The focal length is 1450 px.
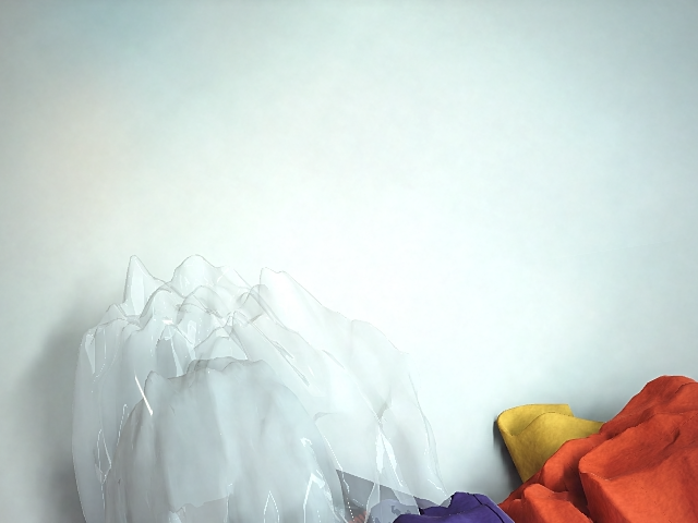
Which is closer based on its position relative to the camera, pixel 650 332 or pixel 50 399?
pixel 50 399

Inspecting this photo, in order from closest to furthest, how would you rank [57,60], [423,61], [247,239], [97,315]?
[97,315], [247,239], [57,60], [423,61]

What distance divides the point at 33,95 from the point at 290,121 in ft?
0.417

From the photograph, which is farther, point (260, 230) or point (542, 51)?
point (542, 51)

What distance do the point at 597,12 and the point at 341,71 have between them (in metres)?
0.184

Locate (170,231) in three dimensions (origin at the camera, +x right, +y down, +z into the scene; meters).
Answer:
(-0.081, -0.014, 0.664)

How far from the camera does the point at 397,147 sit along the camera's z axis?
74.0 cm

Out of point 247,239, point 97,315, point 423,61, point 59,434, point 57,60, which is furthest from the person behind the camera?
point 423,61

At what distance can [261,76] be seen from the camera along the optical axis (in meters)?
0.750

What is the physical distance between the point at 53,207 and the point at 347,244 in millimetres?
137

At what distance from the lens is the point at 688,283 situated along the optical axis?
2.384ft

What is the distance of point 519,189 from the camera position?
742 millimetres

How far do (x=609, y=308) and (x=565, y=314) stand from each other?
0.081 feet

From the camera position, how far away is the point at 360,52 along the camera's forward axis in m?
0.782

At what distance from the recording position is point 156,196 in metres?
0.676

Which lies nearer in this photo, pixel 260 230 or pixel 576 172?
pixel 260 230

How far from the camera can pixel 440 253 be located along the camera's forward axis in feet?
2.289

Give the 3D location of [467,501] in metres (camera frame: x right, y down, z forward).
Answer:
(0.042, 0.085, 0.513)

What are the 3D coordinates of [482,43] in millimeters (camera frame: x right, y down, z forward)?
(75, -123, 815)

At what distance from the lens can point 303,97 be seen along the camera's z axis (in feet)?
2.452

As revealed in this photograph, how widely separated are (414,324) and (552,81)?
210 millimetres

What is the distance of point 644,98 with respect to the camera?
2.683 ft

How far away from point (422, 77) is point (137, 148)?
17.1cm
